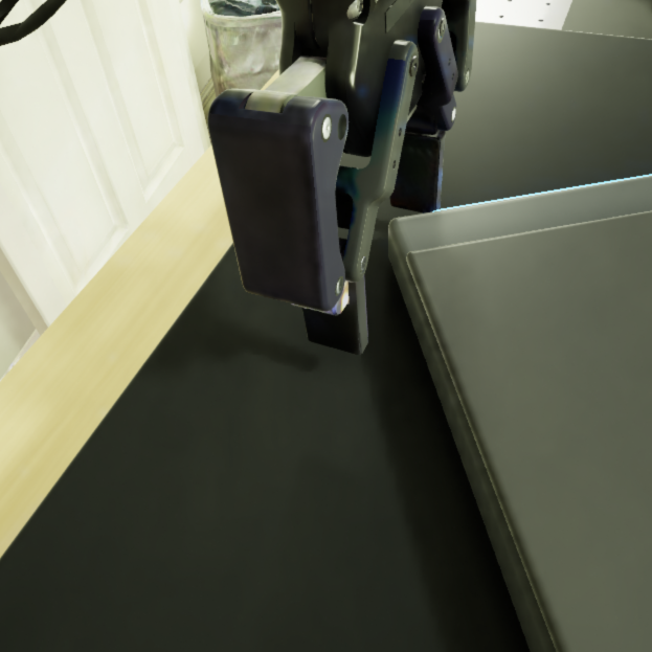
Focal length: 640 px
the point at (395, 481) depth (from camera) - 216 millimetres.
the point at (174, 411) depth (from camera) - 241 millimetres.
the point at (462, 624) depth (from camera) - 185 millimetres.
the point at (574, 648) depth (from camera) - 152 millimetres.
the point at (317, 119) depth (from camera) - 140 millimetres.
the point at (294, 110) depth (from camera) - 140 millimetres.
the point at (629, 456) distance to camera - 184 millimetres.
